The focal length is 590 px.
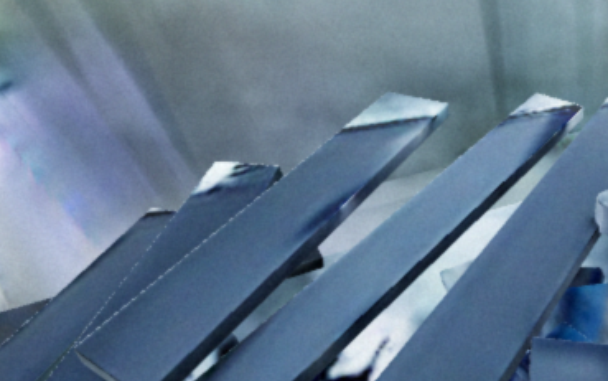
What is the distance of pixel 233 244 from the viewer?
0.149 meters

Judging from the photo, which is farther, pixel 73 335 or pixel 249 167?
pixel 249 167

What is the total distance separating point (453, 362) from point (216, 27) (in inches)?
5.94

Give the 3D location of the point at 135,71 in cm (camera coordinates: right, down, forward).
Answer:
(-6.2, -4.4, 22.9)

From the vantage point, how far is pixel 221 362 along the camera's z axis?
130mm

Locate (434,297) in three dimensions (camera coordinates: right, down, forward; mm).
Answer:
(44, 36, 196)

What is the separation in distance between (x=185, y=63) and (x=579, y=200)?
0.491 feet

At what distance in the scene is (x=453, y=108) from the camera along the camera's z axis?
238 millimetres

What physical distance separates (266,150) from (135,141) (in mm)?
51

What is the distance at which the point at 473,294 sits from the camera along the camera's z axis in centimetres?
12.4

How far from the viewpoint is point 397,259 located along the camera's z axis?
0.462ft

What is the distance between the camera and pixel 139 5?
0.698 feet

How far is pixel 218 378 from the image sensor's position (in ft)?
0.418

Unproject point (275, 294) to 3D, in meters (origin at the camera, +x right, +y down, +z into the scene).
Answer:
(-0.009, 0.037, 0.219)

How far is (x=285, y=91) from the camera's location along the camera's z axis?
0.233 metres

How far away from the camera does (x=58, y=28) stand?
22.0 cm

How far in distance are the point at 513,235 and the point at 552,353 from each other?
3.4 cm

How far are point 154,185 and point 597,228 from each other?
18.7 cm

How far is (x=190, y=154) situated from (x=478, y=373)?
0.171m
